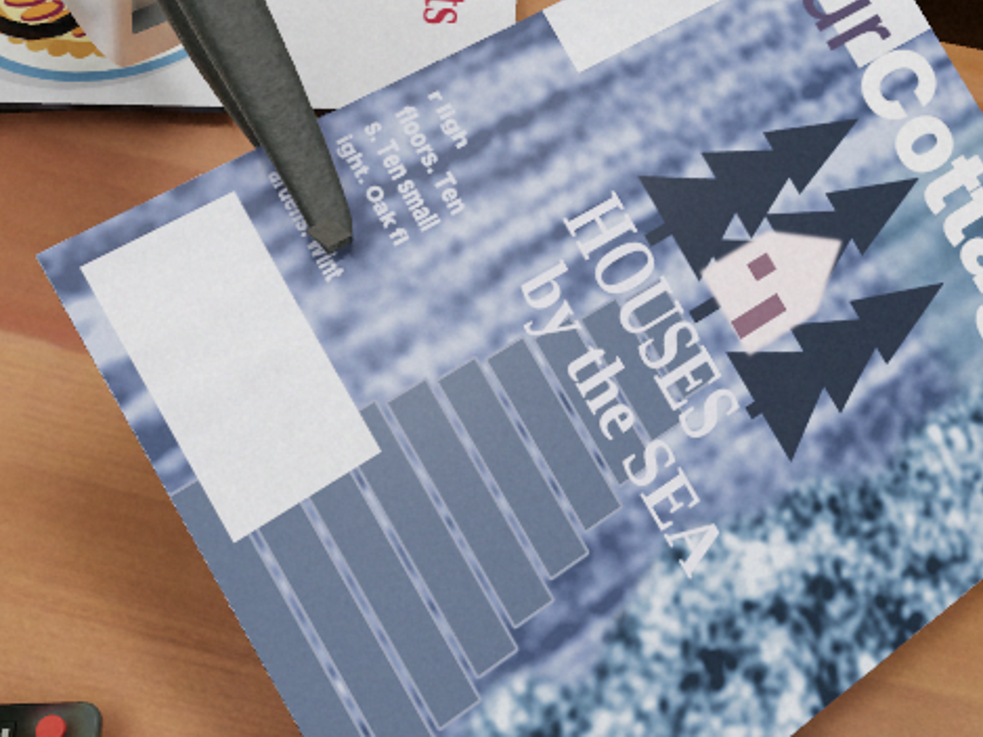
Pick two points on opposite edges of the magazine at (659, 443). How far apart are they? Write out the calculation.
Physical span ≈ 21.5 cm
Endpoints: (444, 56), (812, 717)
Apparent span = sqrt((812 - 444)^2 + (717 - 56)^2) = 757 px
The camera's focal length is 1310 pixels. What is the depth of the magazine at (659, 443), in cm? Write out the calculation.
Distance from the camera = focal length * physical span / apparent span = 1310 * 21.5 / 757 = 37.2 cm
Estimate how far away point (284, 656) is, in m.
0.332
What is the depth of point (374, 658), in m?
0.338
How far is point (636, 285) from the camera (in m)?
0.383
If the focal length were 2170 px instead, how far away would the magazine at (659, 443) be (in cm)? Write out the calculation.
Distance from the camera = focal length * physical span / apparent span = 2170 * 21.5 / 757 = 61.6 cm
